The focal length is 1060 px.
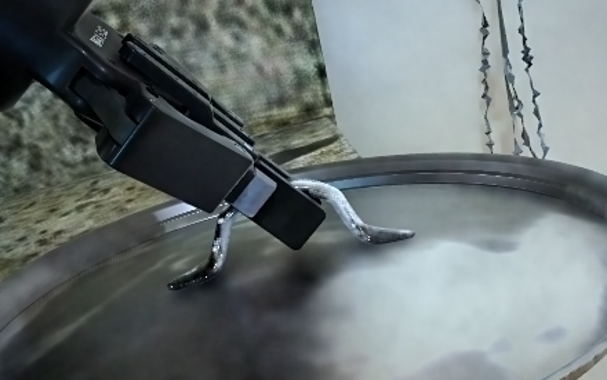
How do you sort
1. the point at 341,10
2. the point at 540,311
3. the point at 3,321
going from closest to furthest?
the point at 540,311 → the point at 3,321 → the point at 341,10

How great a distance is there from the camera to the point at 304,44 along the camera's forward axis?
76.1cm

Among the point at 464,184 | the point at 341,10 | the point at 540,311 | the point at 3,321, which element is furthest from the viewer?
the point at 341,10

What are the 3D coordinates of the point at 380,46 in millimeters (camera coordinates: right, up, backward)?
(57, 107, -788)

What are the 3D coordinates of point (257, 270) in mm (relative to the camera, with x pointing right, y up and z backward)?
(-19, -34, -447)

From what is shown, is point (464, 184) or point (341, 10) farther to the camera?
point (341, 10)

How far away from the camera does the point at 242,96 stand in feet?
2.507

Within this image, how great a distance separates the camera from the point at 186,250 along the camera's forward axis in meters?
0.504

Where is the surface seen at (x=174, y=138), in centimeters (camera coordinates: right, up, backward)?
(-4.6, 1.8, -37.9)

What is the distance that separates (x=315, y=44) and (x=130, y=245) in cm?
25.0

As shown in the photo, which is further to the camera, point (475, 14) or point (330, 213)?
point (475, 14)

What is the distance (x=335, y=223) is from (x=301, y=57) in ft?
0.977

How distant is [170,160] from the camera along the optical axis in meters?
0.384

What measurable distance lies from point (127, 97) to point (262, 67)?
1.255 feet

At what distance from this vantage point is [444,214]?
486 mm

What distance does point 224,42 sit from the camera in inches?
29.50

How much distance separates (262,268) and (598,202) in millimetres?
164

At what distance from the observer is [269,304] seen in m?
0.417

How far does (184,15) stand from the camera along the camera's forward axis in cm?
73.8

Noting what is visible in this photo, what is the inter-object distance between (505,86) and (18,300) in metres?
0.440

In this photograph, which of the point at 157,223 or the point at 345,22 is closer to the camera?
the point at 157,223

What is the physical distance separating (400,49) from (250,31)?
118mm

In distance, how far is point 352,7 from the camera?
775mm
